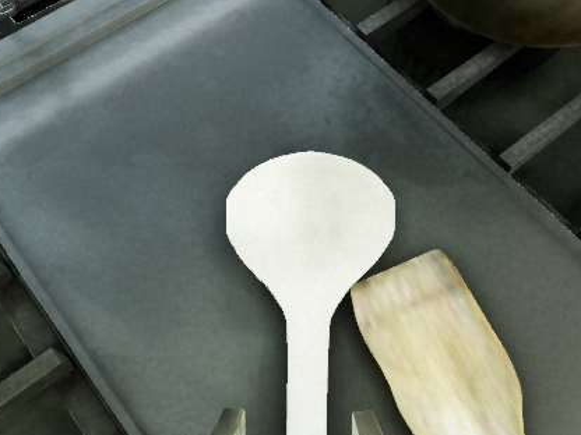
The camera depth at the white spoon at (337, 232) is 27.5 centimeters.
In camera coordinates, the surface at (461, 168) has a depth of 29.8 centimeters.
Of the surface at (186, 282) and the surface at (263, 36), the shallower in depth is the surface at (186, 282).
The z-distance from the camera to the wooden spatula at (432, 335) is 24.4 centimeters.
The surface at (124, 191) sits 29.9 centimeters from the camera.
